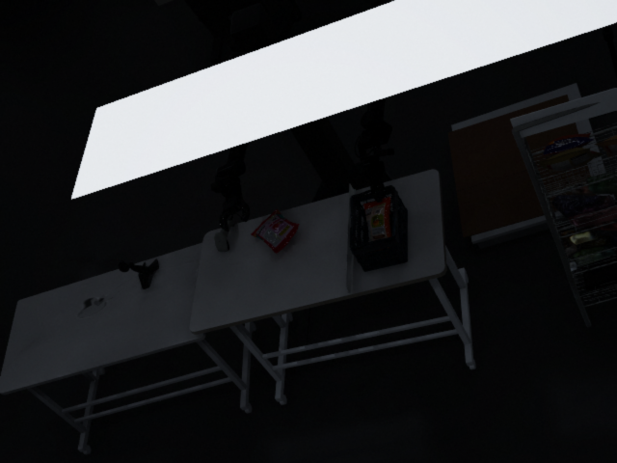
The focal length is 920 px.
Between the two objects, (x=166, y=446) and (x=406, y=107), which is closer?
(x=166, y=446)

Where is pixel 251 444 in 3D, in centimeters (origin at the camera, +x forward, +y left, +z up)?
(456.1, 28.4, -105.4)

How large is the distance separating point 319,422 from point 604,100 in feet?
7.001

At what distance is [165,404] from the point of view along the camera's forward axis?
4.976 meters

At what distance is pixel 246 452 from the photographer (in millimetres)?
4540

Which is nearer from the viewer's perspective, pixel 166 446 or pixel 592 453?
pixel 592 453

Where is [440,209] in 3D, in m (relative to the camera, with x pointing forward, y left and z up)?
(3.959, -0.566, 0.093)

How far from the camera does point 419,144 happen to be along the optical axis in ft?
17.739

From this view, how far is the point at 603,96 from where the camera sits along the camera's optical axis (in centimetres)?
313.0

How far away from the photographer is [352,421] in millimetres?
4389

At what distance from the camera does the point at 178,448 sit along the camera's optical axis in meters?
4.745

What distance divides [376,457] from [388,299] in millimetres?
887

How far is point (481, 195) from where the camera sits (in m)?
4.814

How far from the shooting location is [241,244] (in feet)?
14.317

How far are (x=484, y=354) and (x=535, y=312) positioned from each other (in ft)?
1.034

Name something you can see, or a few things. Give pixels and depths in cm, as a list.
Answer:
- orange snack bag (375, 221): 384.9 cm
- white wire rack (603, 105): 315.9 cm
- red snack bag (280, 226): 423.7 cm

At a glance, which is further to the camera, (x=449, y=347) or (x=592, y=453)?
(x=449, y=347)

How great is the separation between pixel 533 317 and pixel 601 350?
0.369 m
